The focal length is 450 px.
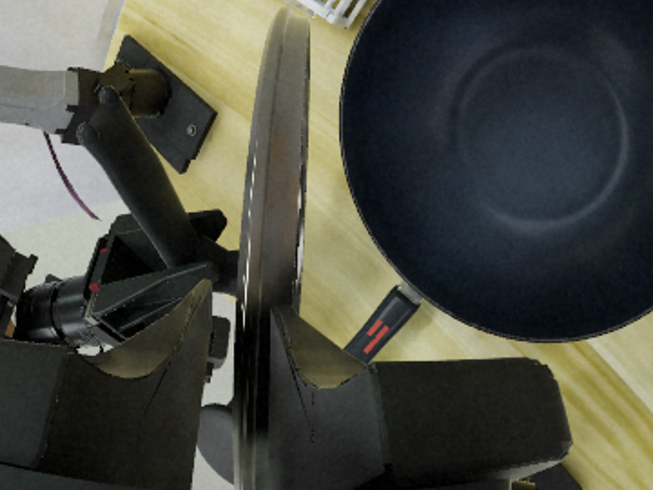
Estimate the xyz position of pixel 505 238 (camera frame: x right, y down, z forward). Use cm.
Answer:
(16.4, -0.6, 38.7)

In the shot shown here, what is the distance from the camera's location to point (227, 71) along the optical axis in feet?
1.62

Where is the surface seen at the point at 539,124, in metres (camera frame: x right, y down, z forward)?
(0.188, -0.104, 0.350)

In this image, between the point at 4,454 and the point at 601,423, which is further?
the point at 601,423

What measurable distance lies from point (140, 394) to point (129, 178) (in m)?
0.15

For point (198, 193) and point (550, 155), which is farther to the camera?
point (198, 193)

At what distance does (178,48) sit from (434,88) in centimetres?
33.8

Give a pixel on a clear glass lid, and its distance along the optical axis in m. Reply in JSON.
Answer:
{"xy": [265, 251], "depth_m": 0.119}

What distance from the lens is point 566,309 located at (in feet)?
1.09

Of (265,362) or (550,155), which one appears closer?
(265,362)

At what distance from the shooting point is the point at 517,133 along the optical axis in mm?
362

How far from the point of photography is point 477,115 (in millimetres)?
375

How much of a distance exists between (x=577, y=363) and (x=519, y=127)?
9.17 inches

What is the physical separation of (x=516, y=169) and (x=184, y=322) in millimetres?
351

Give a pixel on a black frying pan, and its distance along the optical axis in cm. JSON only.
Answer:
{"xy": [490, 144], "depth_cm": 37.7}

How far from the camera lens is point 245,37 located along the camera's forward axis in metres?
0.47

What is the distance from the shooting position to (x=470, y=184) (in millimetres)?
396

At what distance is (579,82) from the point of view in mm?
322

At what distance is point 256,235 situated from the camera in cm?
11.5
